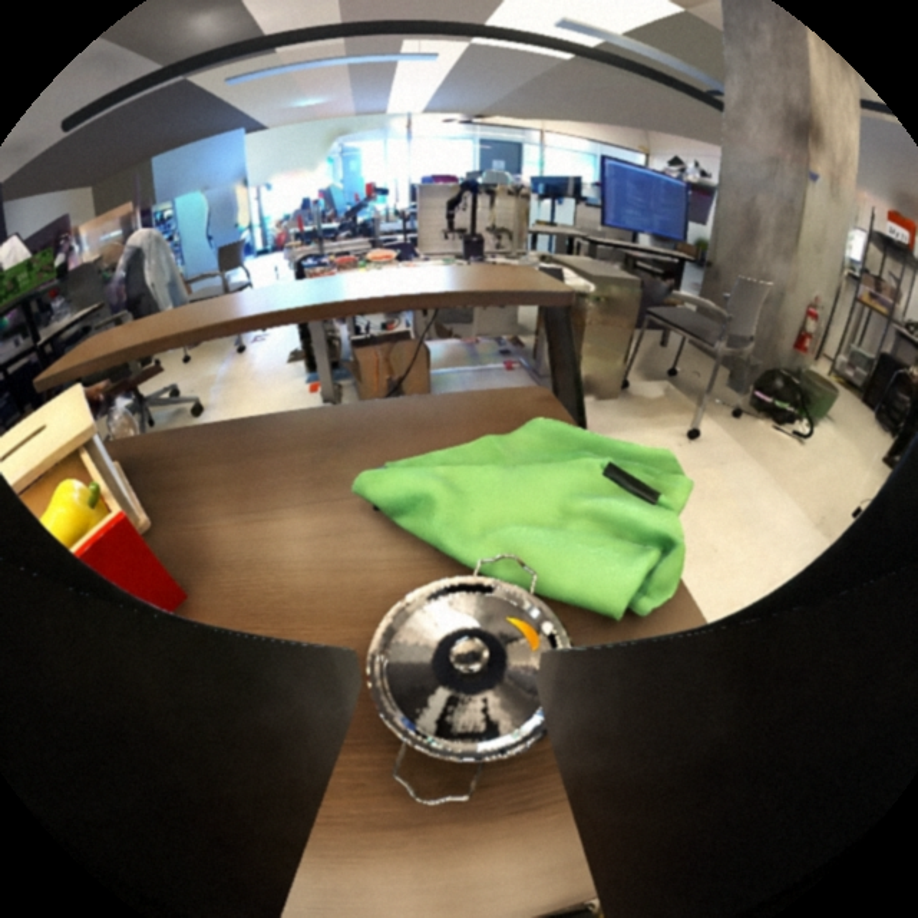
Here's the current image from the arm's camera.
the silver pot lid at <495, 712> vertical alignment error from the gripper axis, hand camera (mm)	down 73
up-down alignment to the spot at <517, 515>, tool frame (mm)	down 32
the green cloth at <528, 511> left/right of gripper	right
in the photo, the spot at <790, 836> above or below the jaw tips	below
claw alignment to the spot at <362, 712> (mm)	left 49, down 100
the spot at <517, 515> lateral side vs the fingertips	right
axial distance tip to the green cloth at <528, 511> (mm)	188
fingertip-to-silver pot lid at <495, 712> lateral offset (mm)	right 19
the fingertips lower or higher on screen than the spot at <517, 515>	lower
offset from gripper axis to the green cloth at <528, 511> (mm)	right 53, down 30
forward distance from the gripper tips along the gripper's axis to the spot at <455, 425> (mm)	306
